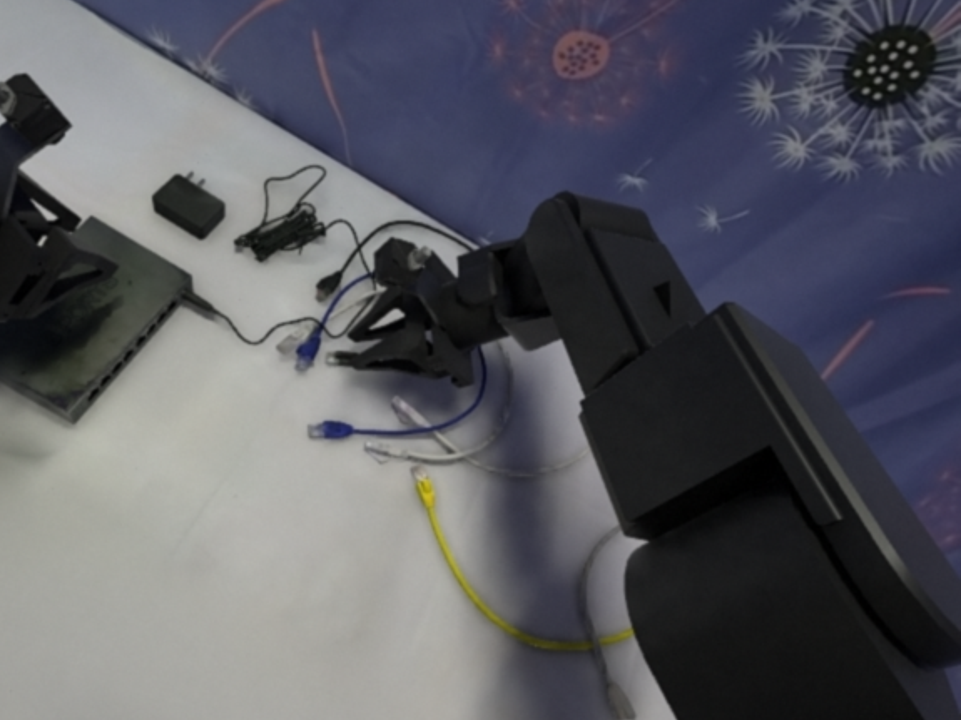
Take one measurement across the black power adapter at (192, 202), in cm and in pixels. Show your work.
Physical size: about 4.4 cm
Edge pixels: (172, 223), (205, 190)
Size in the image = sqrt((205 - 172)^2 + (223 - 190)^2) = 47 px
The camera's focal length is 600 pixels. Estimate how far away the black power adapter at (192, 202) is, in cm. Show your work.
Depth = focal length * physical size / size in the image = 600 * 4.4 / 47 = 56.2 cm
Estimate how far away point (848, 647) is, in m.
0.214
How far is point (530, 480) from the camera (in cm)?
58.2
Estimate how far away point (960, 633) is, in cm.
20.9
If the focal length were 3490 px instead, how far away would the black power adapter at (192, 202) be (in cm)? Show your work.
Depth = focal length * physical size / size in the image = 3490 * 4.4 / 47 = 326.7 cm
